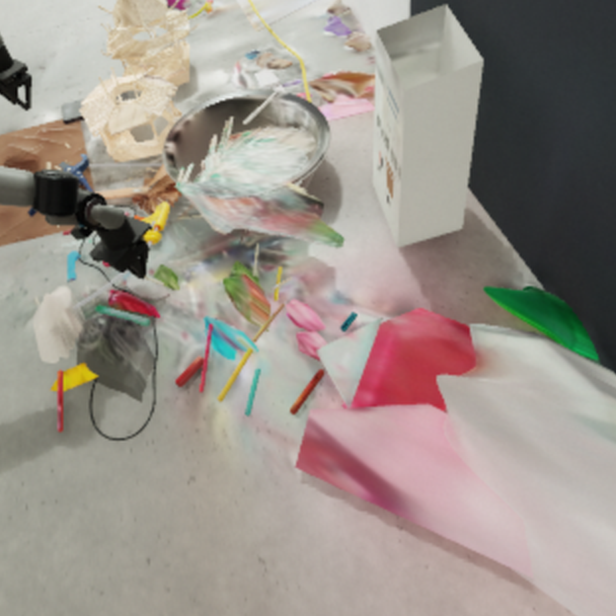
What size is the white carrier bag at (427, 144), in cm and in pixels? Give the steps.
True size ≈ 38.1 cm
Endpoints: (425, 238), (430, 10)
Size in the image = √((430 - 425)² + (238 - 10)²) = 228 px
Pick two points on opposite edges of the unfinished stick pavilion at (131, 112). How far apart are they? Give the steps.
True size ≈ 20.9 cm
Endpoints: (105, 145), (162, 77)
Size in the image = √((162 - 105)² + (145 - 77)²) = 89 px
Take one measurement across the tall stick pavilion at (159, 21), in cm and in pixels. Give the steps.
True size ≈ 18.2 cm
Endpoints: (114, 21), (187, 21)
Size in the image = 187 - 114 = 73 px
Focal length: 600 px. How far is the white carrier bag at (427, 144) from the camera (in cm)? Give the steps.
Depth = focal length · true size / size in the image = 600 · 38.1 / 228 = 100.3 cm
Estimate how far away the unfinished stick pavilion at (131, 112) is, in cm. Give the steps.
Depth = focal length · true size / size in the image = 600 · 20.9 / 89 = 140.9 cm
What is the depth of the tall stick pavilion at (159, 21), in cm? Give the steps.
Depth = focal length · true size / size in the image = 600 · 18.2 / 73 = 149.6 cm
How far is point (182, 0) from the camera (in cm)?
174.7
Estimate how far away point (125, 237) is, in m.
1.013
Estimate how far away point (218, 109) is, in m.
1.297
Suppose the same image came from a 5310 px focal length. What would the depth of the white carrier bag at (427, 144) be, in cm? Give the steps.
Depth = focal length · true size / size in the image = 5310 · 38.1 / 228 = 887.3 cm
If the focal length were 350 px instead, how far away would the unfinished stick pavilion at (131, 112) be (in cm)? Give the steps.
Depth = focal length · true size / size in the image = 350 · 20.9 / 89 = 82.2 cm
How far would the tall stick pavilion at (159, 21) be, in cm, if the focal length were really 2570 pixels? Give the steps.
Depth = focal length · true size / size in the image = 2570 · 18.2 / 73 = 640.7 cm
